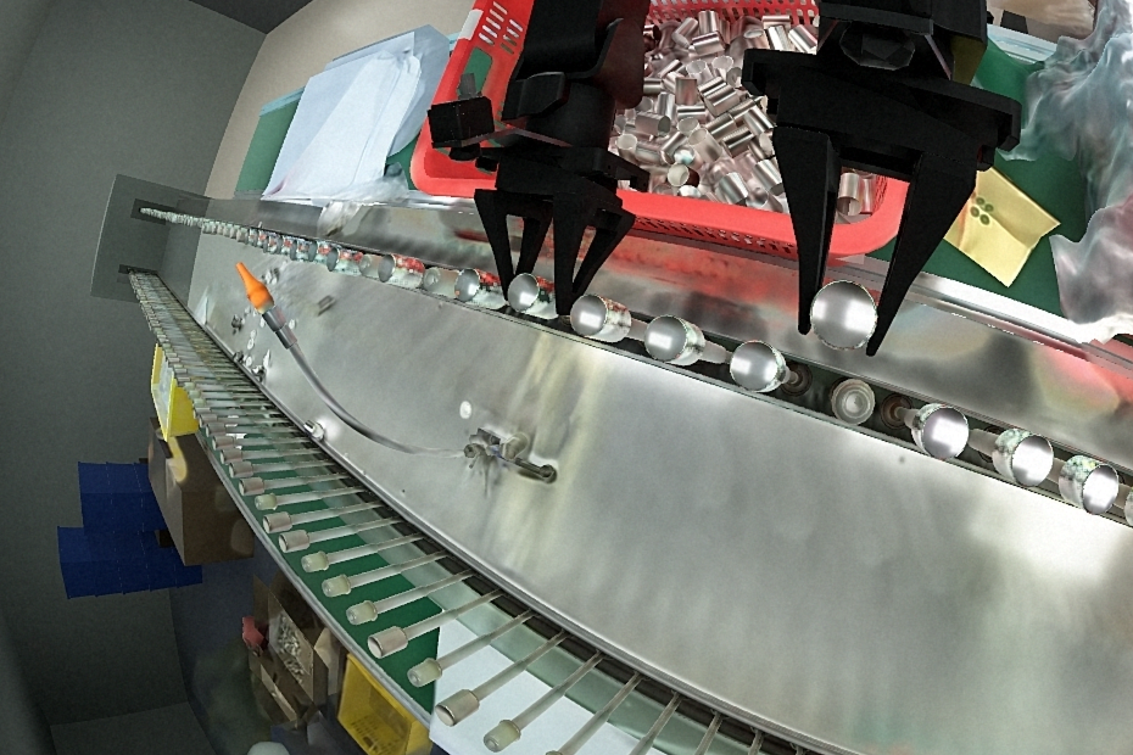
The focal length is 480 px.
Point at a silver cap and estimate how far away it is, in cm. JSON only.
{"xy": [843, 330], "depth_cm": 15.1}
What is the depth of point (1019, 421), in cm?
28.3
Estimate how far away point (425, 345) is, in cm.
65.7
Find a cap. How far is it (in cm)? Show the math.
Pixel: (763, 359)
Edges: (757, 341), (757, 392)
Apparent size = 392 − 341 = 51 px
Actual size ≈ 2.5 cm
Distance = focal length × actual size / apparent size = 480 × 2.5 / 51 = 23.5 cm
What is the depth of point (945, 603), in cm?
30.1
